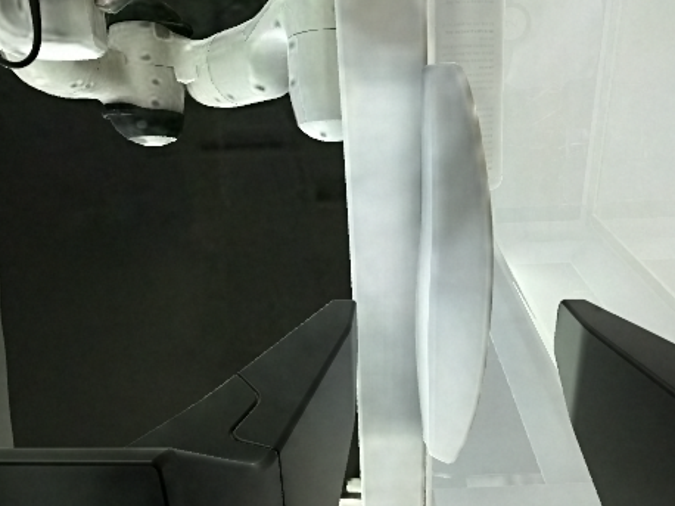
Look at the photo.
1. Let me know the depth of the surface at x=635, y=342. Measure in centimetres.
8.4 cm
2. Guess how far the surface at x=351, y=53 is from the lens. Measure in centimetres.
10.9 cm
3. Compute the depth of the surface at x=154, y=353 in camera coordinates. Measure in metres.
1.200 m
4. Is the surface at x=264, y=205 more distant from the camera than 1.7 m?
no
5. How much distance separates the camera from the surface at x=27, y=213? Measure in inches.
47.2 in
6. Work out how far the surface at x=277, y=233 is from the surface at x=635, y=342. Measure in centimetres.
110.7 cm
